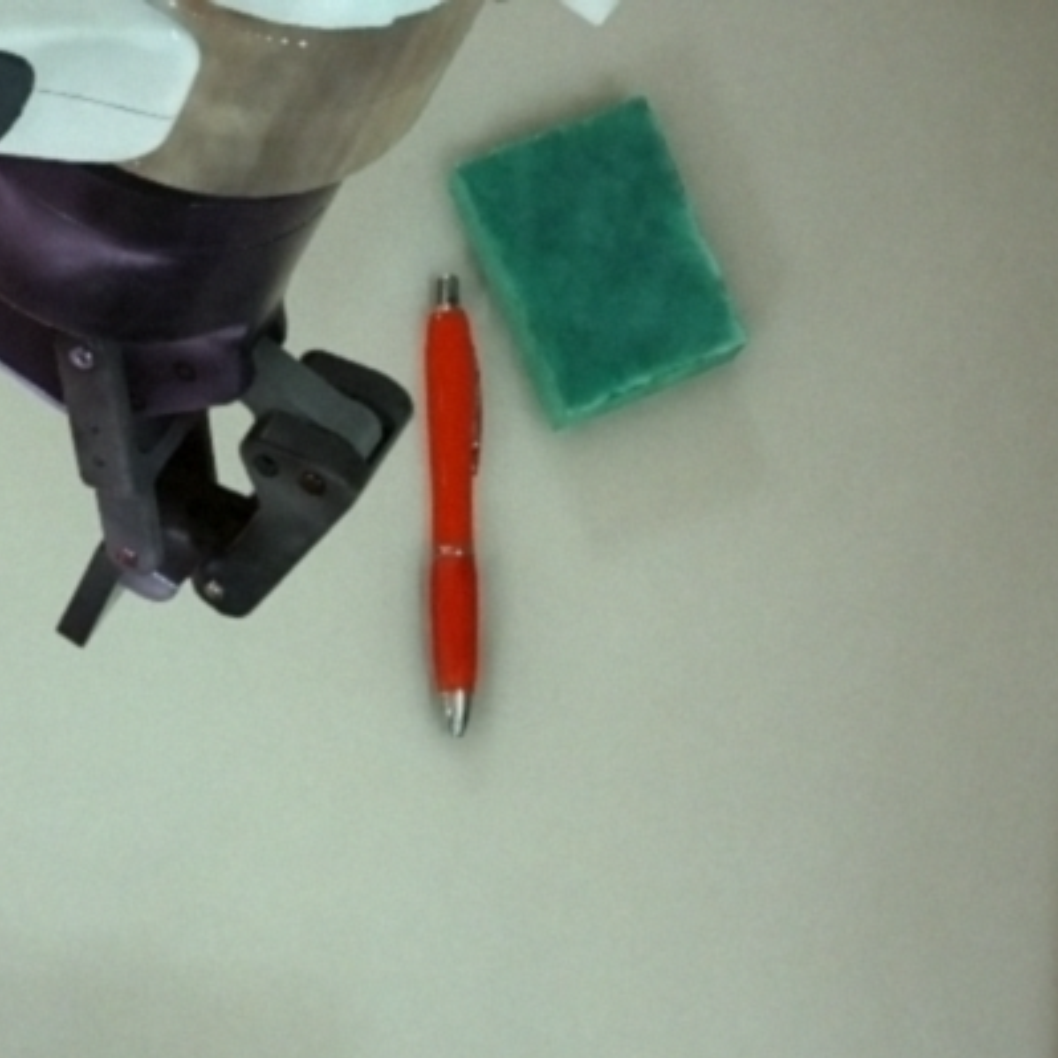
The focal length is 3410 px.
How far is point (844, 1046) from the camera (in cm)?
98.0
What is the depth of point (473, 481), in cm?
100.1
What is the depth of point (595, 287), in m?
0.994
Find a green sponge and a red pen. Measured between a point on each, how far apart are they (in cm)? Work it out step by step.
Green sponge: at (629, 319), depth ≈ 99.3 cm
Red pen: at (449, 664), depth ≈ 97.9 cm
Gap in the image plane ≈ 11.4 cm
Depth gap = 99.3 − 97.9 = 1.4 cm
Distance = √(gap in the image plane² + depth gap²) = √(11.4² + 1.4²) = 11.5 cm
